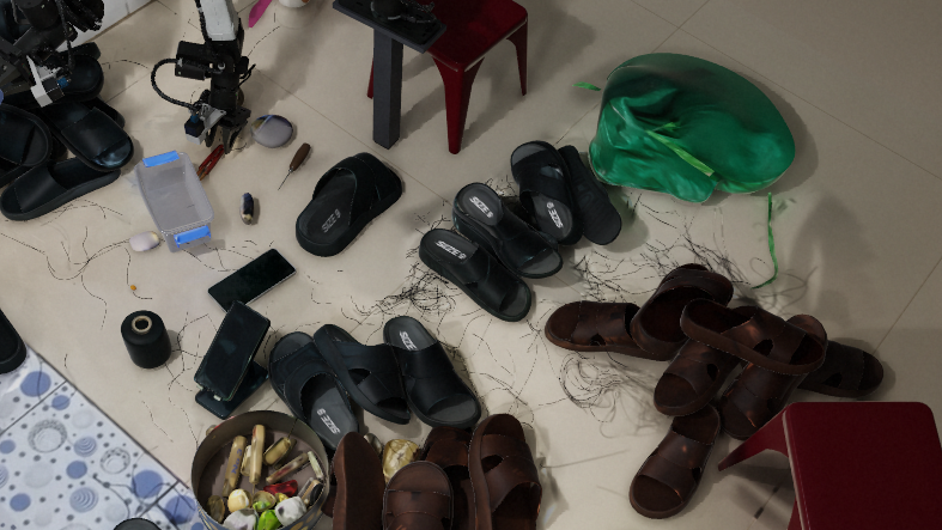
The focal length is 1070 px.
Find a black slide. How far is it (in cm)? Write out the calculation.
Pixel: (96, 132)
Opposite edges: (67, 148), (103, 112)
Size in pixels = sqrt((103 - 67)^2 + (148 - 112)^2) = 51 px
Actual size: about 10.6 cm
Distance from the camera = focal length * actual size / size in pixels = 1070 * 10.6 / 51 = 222.4 cm
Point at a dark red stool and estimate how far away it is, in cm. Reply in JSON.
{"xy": [889, 503], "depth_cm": 161.4}
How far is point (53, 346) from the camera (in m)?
2.007
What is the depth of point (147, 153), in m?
2.277
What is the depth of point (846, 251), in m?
2.255
